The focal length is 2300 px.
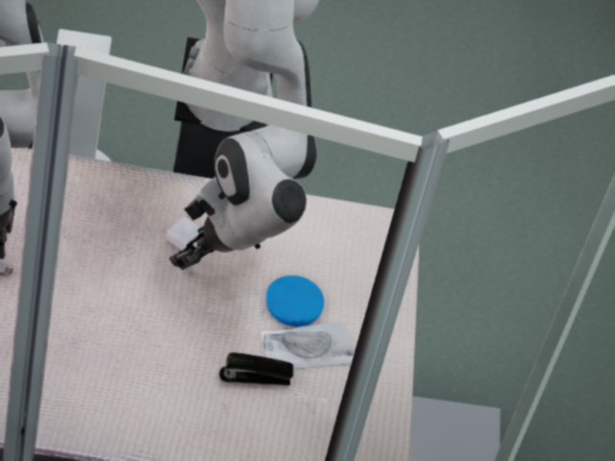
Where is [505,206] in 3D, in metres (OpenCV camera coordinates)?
(0.452, -0.054, 5.233)

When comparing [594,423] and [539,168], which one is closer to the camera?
[594,423]

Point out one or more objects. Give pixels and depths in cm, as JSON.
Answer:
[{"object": "black stapler", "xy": [264, 367], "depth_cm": 388.0}]

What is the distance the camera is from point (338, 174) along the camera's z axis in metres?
5.214

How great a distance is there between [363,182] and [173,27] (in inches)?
24.03

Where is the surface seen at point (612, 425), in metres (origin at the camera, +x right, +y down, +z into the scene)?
(0.651, 0.417, 4.907)

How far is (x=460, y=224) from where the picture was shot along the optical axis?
5181 millimetres

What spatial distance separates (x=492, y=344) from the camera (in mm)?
4989

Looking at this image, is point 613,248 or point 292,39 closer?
point 292,39

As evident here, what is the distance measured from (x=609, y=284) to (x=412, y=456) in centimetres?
68.3

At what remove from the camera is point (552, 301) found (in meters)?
5.088

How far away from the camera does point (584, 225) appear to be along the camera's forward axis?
523.7 centimetres

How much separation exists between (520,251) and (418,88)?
50.5cm

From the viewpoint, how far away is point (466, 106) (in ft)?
17.727

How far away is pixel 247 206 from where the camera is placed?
377.7cm

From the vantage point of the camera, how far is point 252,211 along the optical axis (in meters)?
3.768

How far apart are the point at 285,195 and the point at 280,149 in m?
0.095

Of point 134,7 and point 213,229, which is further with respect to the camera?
point 134,7
